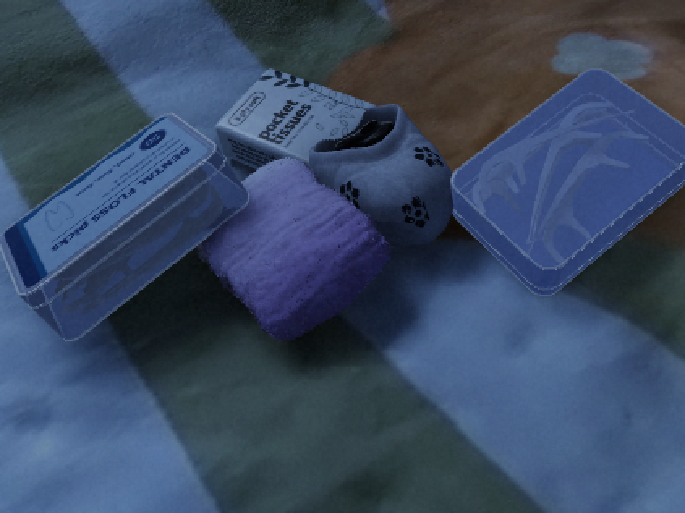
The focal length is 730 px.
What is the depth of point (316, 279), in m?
0.249
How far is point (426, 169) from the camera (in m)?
0.269
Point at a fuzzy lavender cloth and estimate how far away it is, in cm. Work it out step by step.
Position in the image: (290, 237)
Endpoints: (242, 302), (341, 194)
Size in the image = sqrt((341 - 242)^2 + (302 - 194)^2) = 147 px
Real size ≈ 5.3 cm
Depth = focal length * real size / size in the image = 730 * 5.3 / 147 = 26.3 cm
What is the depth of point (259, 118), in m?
0.335
